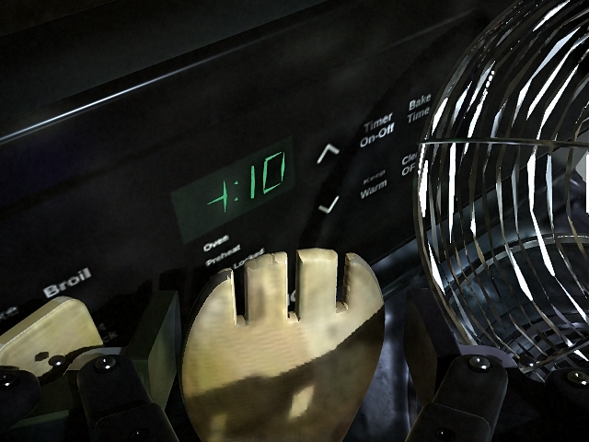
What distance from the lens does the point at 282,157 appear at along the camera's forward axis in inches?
8.06

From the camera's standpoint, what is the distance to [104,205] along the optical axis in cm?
17.0

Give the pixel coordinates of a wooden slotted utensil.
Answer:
(224, 375)

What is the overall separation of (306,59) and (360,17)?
0.91 inches

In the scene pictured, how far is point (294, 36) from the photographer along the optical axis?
0.572ft

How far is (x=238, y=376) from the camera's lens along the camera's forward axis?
0.160 m

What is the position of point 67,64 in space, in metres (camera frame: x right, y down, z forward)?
(-0.061, -0.042, 0.154)

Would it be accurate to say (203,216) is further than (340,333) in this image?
Yes

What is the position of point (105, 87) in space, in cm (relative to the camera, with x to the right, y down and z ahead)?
(-5.0, -3.5, 15.0)

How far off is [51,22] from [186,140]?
50 mm

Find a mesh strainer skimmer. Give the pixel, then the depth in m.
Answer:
(453, 75), 0.190 m

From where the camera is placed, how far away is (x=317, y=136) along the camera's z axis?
210 mm

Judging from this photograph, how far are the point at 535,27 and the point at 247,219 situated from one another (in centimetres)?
11.3

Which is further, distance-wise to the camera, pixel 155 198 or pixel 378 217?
pixel 378 217

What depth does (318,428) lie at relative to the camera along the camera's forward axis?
0.603 feet

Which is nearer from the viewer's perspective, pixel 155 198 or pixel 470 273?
pixel 155 198

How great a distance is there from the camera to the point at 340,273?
10.70 inches

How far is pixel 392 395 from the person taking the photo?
1.342 feet

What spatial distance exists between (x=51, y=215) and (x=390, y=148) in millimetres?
139
